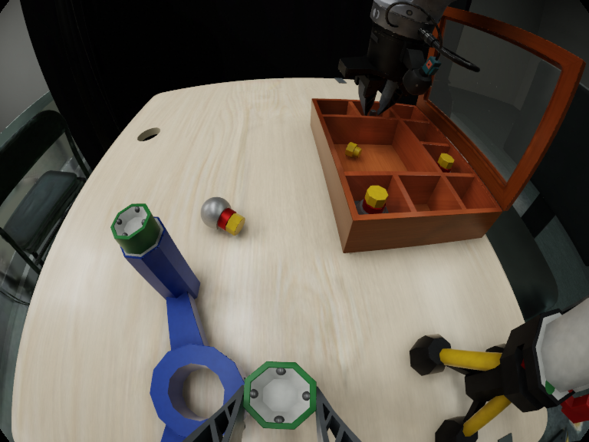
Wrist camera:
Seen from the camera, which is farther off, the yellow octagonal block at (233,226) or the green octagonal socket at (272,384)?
yellow octagonal block

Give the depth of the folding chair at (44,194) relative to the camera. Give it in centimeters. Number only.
62.5

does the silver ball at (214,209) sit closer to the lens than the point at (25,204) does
yes

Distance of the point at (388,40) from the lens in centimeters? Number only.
21.4

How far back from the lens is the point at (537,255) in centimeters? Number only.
40.3

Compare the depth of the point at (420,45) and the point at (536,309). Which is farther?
point at (536,309)

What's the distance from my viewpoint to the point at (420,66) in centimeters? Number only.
21.8

